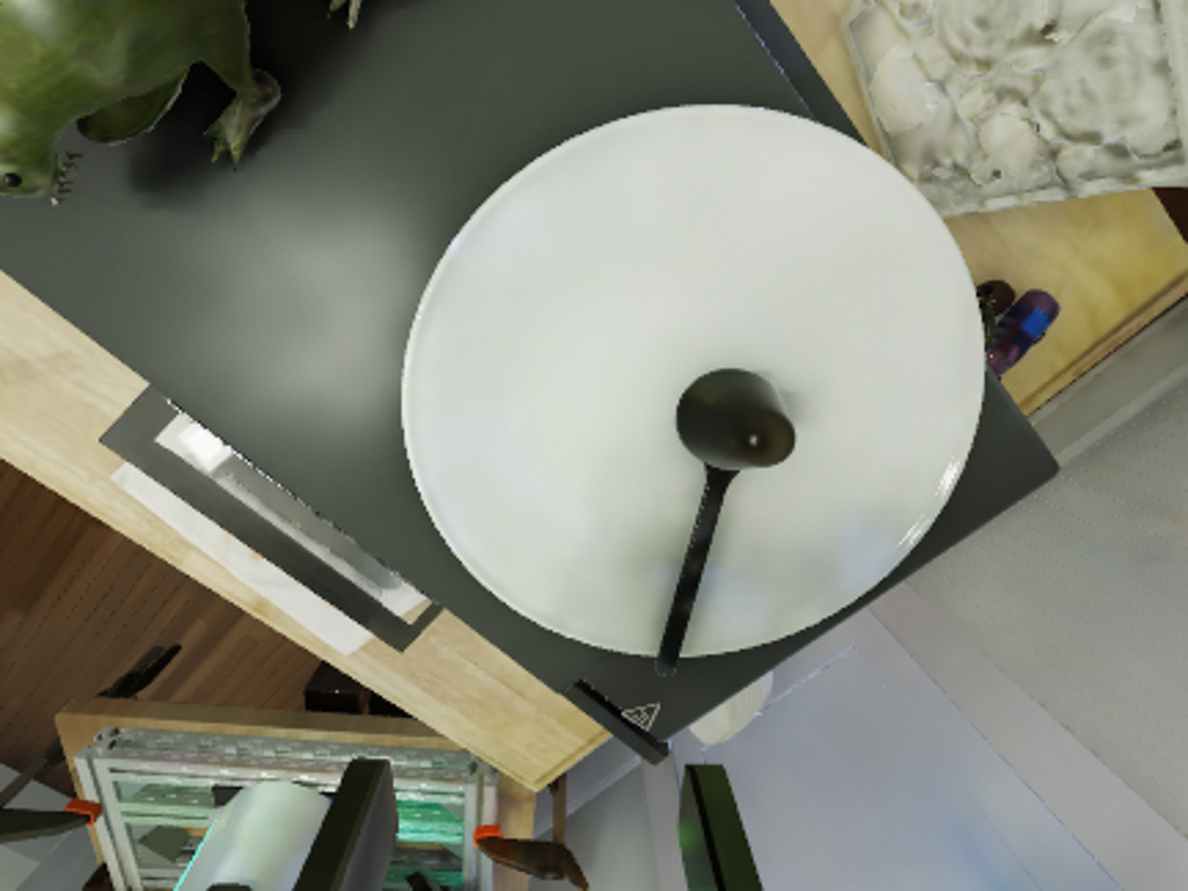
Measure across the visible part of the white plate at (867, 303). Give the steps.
Physical span ~ 17.3 cm
Edge pixels: (486, 586), (900, 173)
Span in the image = sqrt((900 - 486)**2 + (586 - 173)**2) = 585 px
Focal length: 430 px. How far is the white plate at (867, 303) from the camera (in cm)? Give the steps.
Distance from the camera = focal length * physical span / span in the image = 430 * 17.3 / 585 = 12.7 cm
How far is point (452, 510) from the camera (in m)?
0.144
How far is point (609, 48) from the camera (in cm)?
12.1
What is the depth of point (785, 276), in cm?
13.1
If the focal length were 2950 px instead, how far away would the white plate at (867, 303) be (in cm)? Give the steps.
Distance from the camera = focal length * physical span / span in the image = 2950 * 17.3 / 585 = 87.2 cm
